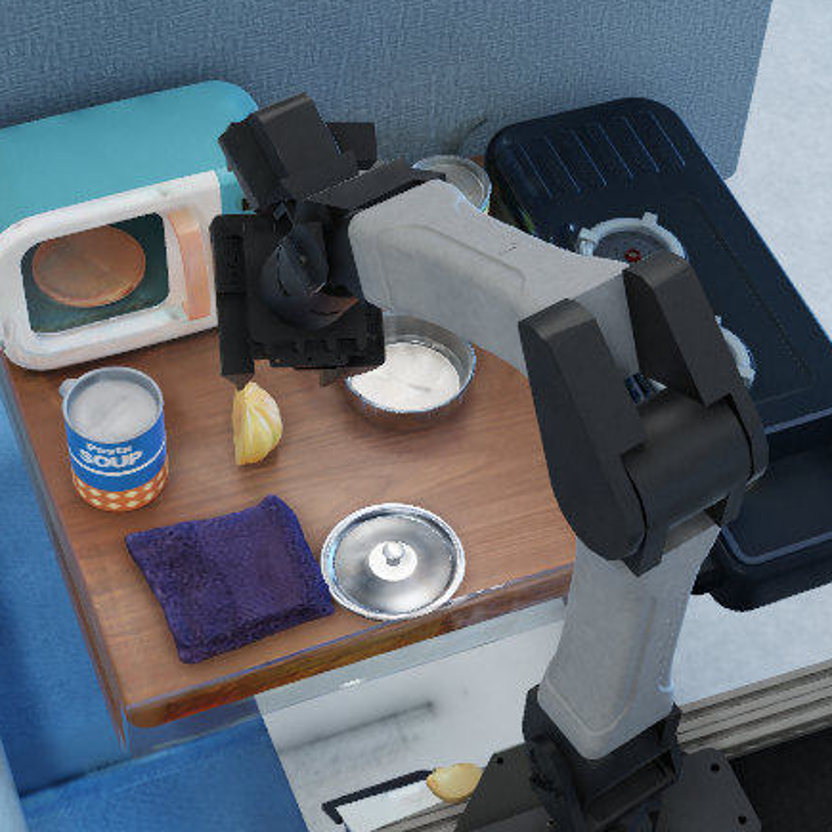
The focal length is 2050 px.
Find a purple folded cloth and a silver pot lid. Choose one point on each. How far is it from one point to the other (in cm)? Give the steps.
Purple folded cloth: at (255, 595), depth ~ 137.0 cm
Silver pot lid: at (419, 567), depth ~ 141.3 cm
Difference across the image ~ 10.6 cm
Depth difference = 141.3 - 137.0 = 4.3 cm
Straight-line distance = sqrt(difference across the image**2 + depth difference**2) = sqrt(10.6**2 + 4.3**2) = 11.4 cm
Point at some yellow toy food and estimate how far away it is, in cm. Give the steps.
Position in the image: (247, 419)
Edge pixels: (257, 384), (257, 460)
Apparent size = 460 - 384 = 76 px
Physical size ~ 5.5 cm
Depth = focal length * physical size / apparent size = 2050 * 5.5 / 76 = 148.4 cm
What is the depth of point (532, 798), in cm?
130.9
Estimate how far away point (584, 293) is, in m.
0.988
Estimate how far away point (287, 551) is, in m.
1.395
